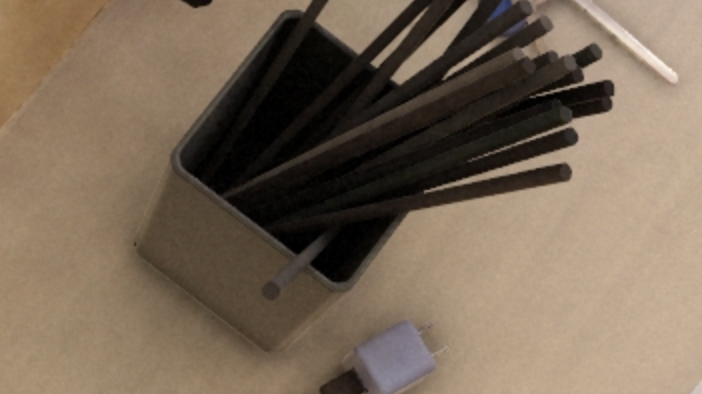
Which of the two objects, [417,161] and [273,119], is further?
[273,119]

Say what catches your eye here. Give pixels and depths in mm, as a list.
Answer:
- chopstick (443, 67): 1076 mm
- lilac charger plug (385, 365): 1184 mm

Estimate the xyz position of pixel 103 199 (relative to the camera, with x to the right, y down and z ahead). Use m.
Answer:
(-0.110, 0.001, 1.207)

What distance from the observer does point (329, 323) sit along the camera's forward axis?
1.21 metres

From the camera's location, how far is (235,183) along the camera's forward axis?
116.4 centimetres

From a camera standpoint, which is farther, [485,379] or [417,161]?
[485,379]

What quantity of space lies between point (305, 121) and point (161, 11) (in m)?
0.14

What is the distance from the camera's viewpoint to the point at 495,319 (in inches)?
48.55

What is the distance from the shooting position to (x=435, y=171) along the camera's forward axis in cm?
108.8

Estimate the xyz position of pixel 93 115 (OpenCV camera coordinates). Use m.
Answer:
(-0.116, -0.037, 1.217)

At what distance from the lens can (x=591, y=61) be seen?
1.05 meters

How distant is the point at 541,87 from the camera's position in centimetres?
105.1

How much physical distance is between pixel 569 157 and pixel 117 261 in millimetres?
220

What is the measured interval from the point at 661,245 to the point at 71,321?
0.28 meters

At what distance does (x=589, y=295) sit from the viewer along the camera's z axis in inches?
49.10

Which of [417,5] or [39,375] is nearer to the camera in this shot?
[417,5]

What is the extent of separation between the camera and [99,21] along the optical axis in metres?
1.23

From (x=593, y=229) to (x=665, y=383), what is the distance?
0.08 m
